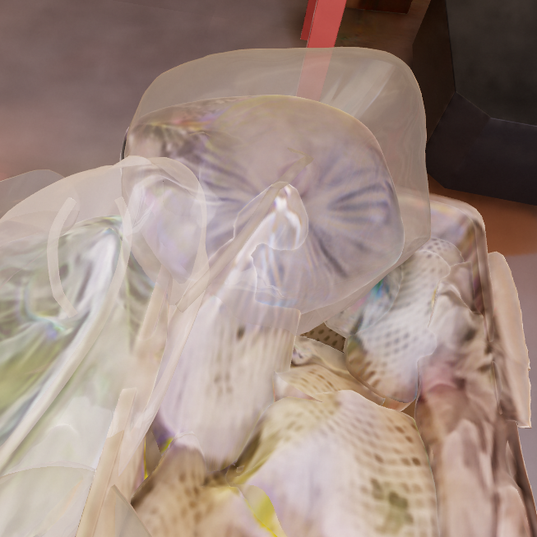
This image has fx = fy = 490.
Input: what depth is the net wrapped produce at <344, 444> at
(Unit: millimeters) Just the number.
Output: 526
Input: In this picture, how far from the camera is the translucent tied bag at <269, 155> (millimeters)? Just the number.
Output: 510
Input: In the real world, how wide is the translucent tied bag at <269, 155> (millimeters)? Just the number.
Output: 306
